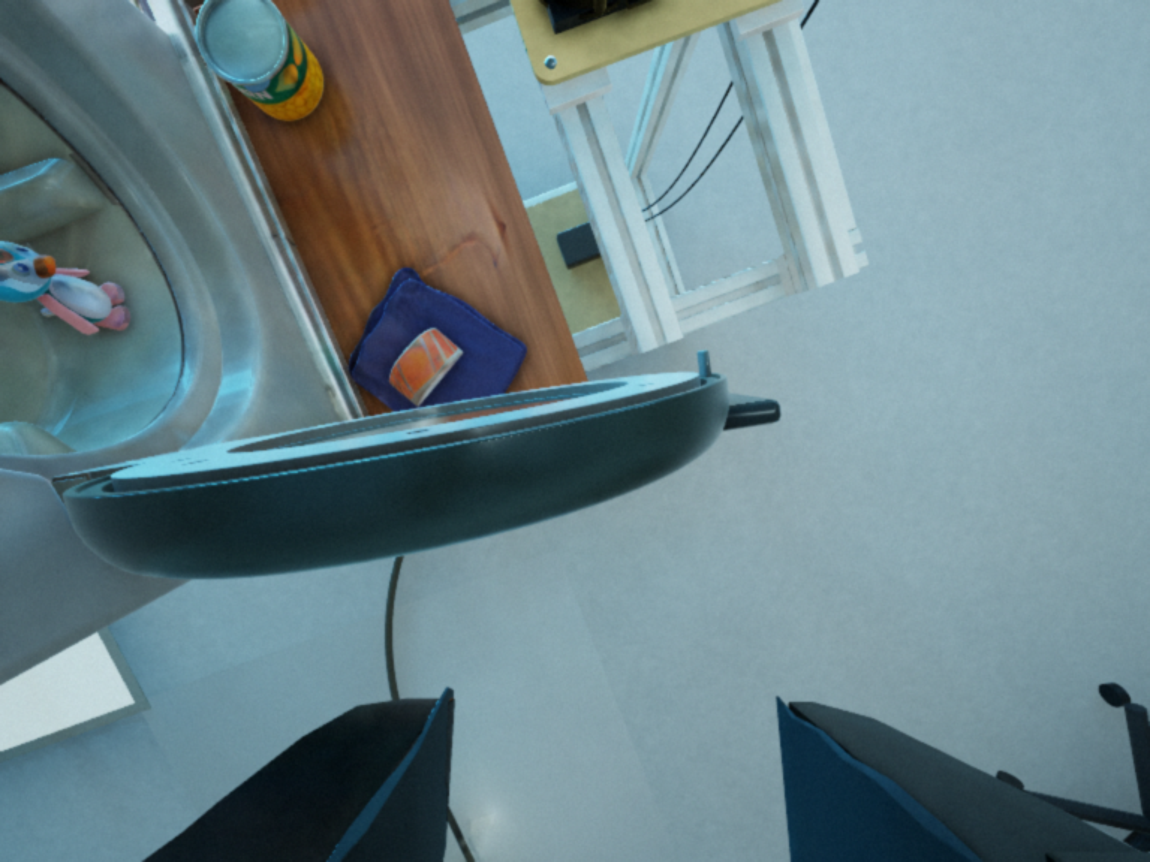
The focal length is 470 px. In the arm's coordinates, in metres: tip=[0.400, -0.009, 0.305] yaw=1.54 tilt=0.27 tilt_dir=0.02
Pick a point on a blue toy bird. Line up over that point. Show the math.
Blue toy bird: at (18, 261)
Where the gripper would land: (576, 438)
Offset right in the picture: about -0.309 m
Offset up in the picture: about 0.122 m
Picture right, in the arm's axes = (cos(yaw), sin(yaw)) = (cos(1.54), sin(1.54)) = (0.031, 1.000)
Picture up, in the arm's axes = (-sin(yaw), cos(yaw)) = (-1.000, 0.031)
Move = offset right * picture right + offset up * picture up = -0.309 * (0.031, 1.000) + 0.122 * (-1.000, 0.031) = (-0.132, -0.305) m
Target = tip + move = (0.400, -0.009) + (-0.132, -0.305) = (0.268, -0.314) m
Length of the move = sqrt((-0.132)^2 + (-0.305)^2) = 0.332 m
Lined up to begin with (within 0.02 m)? 0.332 >= 0.02, so no
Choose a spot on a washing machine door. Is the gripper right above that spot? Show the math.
Washing machine door: at (490, 488)
Where the gripper would land: (576, 438)
Offset right in the picture: about -0.024 m
Offset up in the picture: about 0.035 m (as if seen from straight overhead; perspective puts the point's pixel below the landing spot)
Picture right, in the arm's axes = (cos(yaw), sin(yaw)) = (cos(1.54), sin(1.54)) = (0.031, 1.000)
Picture up, in the arm's axes = (-sin(yaw), cos(yaw)) = (-1.000, 0.031)
Move = offset right * picture right + offset up * picture up = -0.024 * (0.031, 1.000) + 0.035 * (-1.000, 0.031) = (-0.036, -0.023) m
Target = tip + move = (0.400, -0.009) + (-0.036, -0.023) = (0.364, -0.032) m
Length of the move = sqrt((-0.036)^2 + (-0.023)^2) = 0.043 m
Lined up (within 0.02 m)? 0.043 >= 0.02, so no
